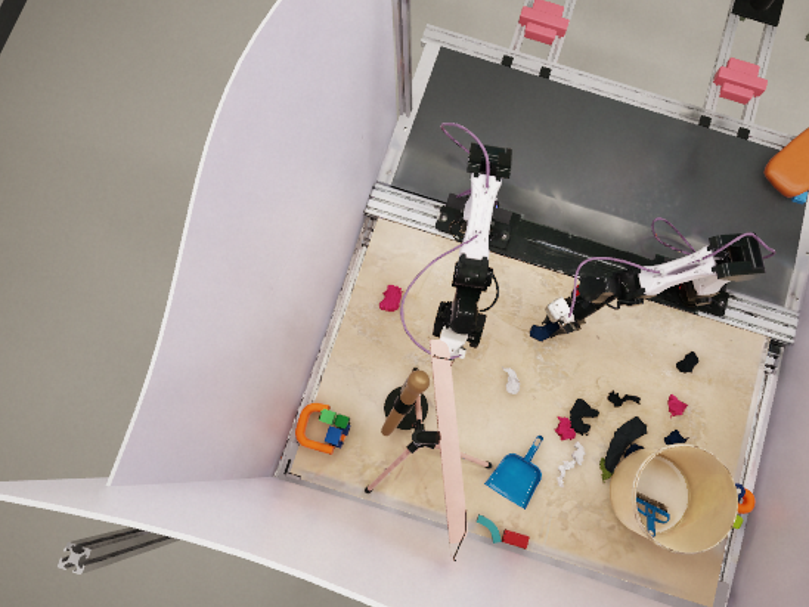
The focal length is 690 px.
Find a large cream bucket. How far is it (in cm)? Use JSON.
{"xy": [685, 476], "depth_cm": 175.1}
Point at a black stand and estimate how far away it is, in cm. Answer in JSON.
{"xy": [400, 414], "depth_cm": 156.1}
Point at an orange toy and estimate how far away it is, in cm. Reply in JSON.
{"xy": [307, 411], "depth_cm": 172.3}
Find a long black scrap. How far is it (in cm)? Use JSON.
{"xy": [629, 436], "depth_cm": 176.6}
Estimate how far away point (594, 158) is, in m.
1.911
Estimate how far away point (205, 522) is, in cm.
71.9
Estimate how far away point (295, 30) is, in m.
1.035
